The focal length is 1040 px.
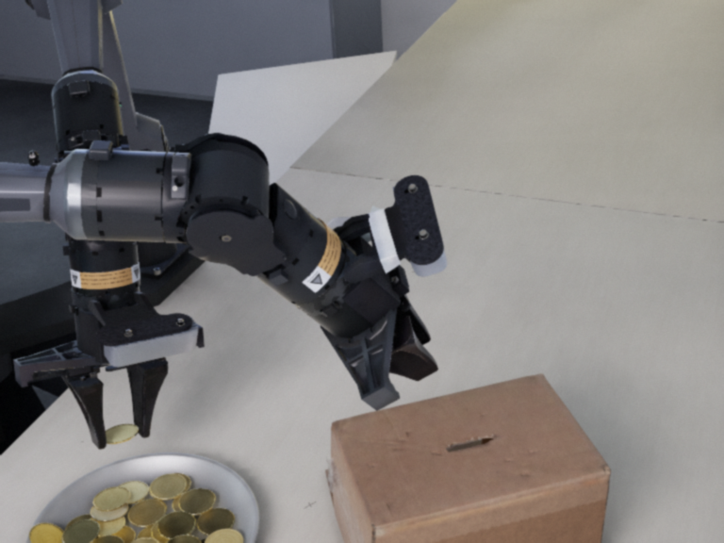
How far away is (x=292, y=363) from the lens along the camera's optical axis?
113.2cm

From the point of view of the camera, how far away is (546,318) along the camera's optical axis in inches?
46.45

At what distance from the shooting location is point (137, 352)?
32.69 inches

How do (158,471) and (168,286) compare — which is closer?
(158,471)

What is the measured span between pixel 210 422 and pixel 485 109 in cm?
85.2

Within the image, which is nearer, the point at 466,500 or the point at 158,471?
the point at 466,500

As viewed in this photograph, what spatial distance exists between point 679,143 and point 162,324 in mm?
979

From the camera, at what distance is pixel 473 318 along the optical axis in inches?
46.76

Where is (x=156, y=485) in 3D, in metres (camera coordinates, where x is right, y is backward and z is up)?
(-0.190, -0.963, -0.198)

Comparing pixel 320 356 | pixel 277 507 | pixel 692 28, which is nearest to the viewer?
pixel 277 507

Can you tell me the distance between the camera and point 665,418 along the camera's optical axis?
3.347ft

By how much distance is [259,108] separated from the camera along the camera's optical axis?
2.667m

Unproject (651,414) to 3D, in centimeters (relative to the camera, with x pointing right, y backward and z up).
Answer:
(28.5, -102.6, -14.1)

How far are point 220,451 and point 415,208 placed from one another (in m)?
0.409

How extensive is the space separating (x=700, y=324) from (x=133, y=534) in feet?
2.118

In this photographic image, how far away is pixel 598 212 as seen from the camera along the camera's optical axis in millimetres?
1387

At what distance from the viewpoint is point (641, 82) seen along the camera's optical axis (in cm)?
177.0
